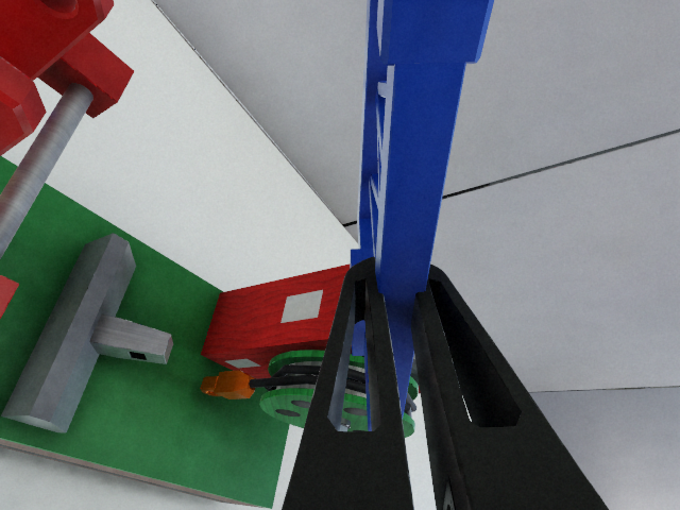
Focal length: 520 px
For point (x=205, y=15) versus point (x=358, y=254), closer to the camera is point (x=358, y=254).
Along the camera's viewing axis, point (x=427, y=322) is 99 millimeters out.
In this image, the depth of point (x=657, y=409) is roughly 690 millimeters.
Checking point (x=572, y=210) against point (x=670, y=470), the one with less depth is point (x=572, y=210).
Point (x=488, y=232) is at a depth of 508 millimeters.
